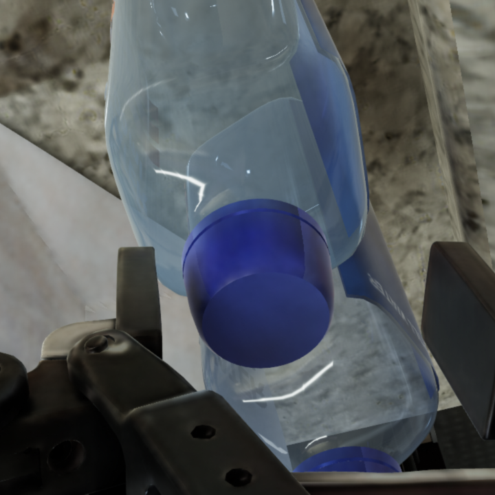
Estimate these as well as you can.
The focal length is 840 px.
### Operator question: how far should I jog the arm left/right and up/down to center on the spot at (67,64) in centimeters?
Go 5.9 cm left and 1.1 cm up.

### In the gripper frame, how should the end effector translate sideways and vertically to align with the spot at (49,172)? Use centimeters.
In the gripper's own frame, pointing the fingers straight at the spot at (49,172) calls for a shift of 6.8 cm left and 3.3 cm down.

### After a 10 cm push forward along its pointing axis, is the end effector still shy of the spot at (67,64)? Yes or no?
yes

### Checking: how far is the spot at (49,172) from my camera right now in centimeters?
The depth is 34.5 cm.

